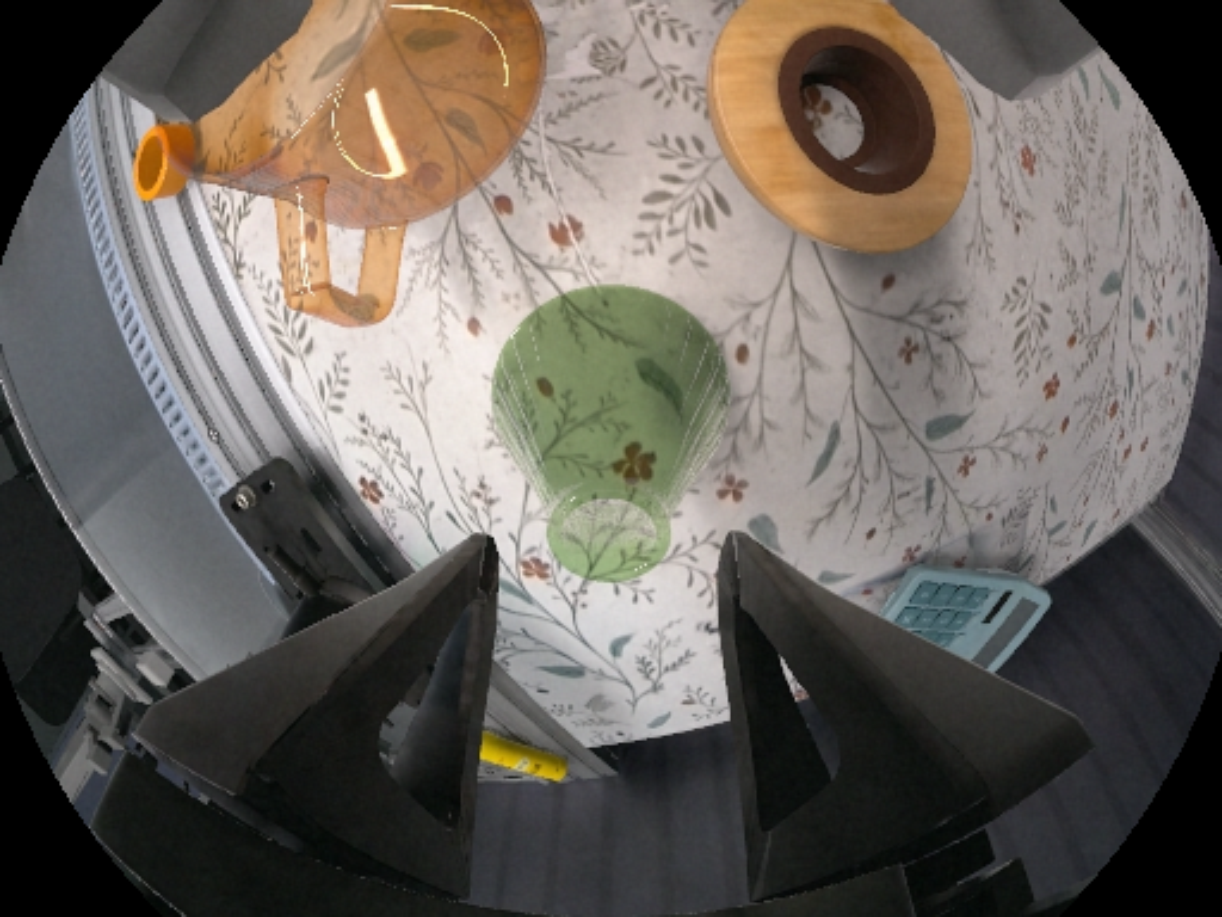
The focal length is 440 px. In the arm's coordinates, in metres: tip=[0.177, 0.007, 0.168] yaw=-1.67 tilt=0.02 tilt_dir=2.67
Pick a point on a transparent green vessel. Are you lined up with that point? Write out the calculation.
Transparent green vessel: at (631, 404)
Spot straight below the gripper: (611, 404)
Gap right in the picture ≈ 0.005 m
Gap up in the picture ≈ 0.022 m
Picture right, in the arm's axes = (cos(yaw), sin(yaw)) = (cos(-1.67), sin(-1.67)) = (-0.099, -0.995)
Picture up, in the arm's axes = (-sin(yaw), cos(yaw)) = (0.995, -0.099)
Move = gap right × picture right + gap up × picture up = 0.005 × (-0.099, -0.995) + 0.022 × (0.995, -0.099) = (0.021, -0.007) m
Target = tip + move = (0.177, 0.007) + (0.021, -0.007) = (0.198, 0.000) m
Length of the move = √(0.021² + (-0.007)²) = 0.022 m
Lined up (within 0.02 m)? 0.022 ≥ 0.02, so no
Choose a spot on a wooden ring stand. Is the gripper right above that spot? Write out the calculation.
Wooden ring stand: at (764, 75)
Spot straight below the gripper: (611, 404)
Gap right in the picture ≈ 0.045 m
Gap up in the picture ≈ 0.121 m
Picture right, in the arm's axes = (cos(yaw), sin(yaw)) = (cos(-1.67), sin(-1.67)) = (-0.099, -0.995)
Picture up, in the arm's axes = (-sin(yaw), cos(yaw)) = (0.995, -0.099)
Move = gap right × picture right + gap up × picture up = 0.045 × (-0.099, -0.995) + 0.121 × (0.995, -0.099) = (0.116, -0.057) m
Target = tip + move = (0.177, 0.007) + (0.116, -0.057) = (0.293, -0.050) m
Length of the move = √(0.116² + (-0.057)²) = 0.129 m
Lined up (within 0.02 m)? 0.129 ≥ 0.02, so no
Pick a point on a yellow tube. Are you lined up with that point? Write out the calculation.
Yellow tube: at (526, 755)
Spot straight below the gripper: (611, 404)
Gap right in the picture ≈ -0.075 m
Gap up in the picture ≈ -0.311 m
Picture right, in the arm's axes = (cos(yaw), sin(yaw)) = (cos(-1.67), sin(-1.67)) = (-0.099, -0.995)
Picture up, in the arm's axes = (-sin(yaw), cos(yaw)) = (0.995, -0.099)
Move = gap right × picture right + gap up × picture up = -0.075 × (-0.099, -0.995) + (-0.311) × (0.995, -0.099) = (-0.302, 0.105) m
Target = tip + move = (0.177, 0.007) + (-0.302, 0.105) = (-0.125, 0.112) m
Length of the move = √((-0.302)² + 0.105²) = 0.320 m
Lined up (within 0.02 m)? 0.320 ≥ 0.02, so no
